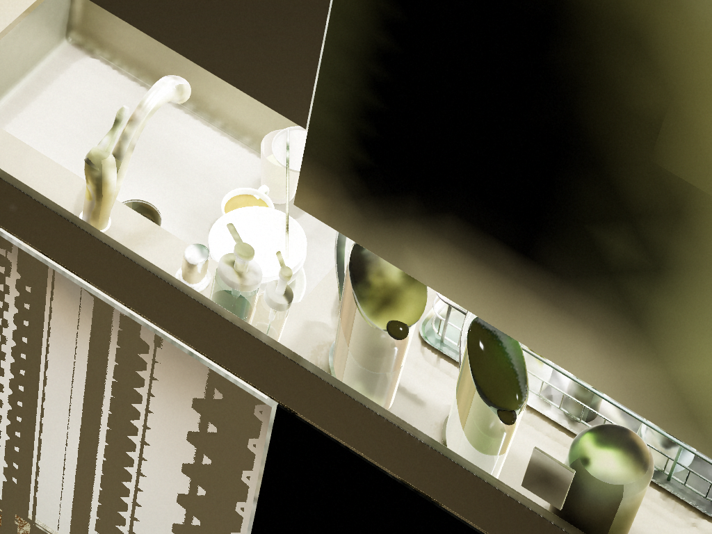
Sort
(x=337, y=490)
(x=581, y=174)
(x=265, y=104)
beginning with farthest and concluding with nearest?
(x=337, y=490)
(x=265, y=104)
(x=581, y=174)

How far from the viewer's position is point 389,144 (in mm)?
3561

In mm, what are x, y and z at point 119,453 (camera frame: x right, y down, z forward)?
(-400, 316, 4484)

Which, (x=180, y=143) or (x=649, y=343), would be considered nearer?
(x=649, y=343)

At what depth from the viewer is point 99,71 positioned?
4705mm

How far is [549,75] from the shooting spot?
329.7 cm

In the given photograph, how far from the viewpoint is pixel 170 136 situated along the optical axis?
4.634m

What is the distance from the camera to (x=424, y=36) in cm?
338.4

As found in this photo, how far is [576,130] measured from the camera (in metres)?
3.333

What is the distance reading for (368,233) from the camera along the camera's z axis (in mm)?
3711

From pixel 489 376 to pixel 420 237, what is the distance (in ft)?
0.996

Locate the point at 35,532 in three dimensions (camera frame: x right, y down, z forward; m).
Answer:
(-0.587, 0.485, 4.838)

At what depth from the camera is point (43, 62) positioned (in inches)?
184.83

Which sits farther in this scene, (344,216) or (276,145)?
(276,145)

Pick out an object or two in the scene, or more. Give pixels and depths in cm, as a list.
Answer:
- soap dispenser (269, 319): 407.3 cm
- sink faucet lever (119, 117): 411.0 cm
- thin rod (288, 217): 439.3 cm

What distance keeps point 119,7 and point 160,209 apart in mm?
867

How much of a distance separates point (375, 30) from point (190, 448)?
1.150 m

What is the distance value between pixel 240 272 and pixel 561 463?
0.614 meters
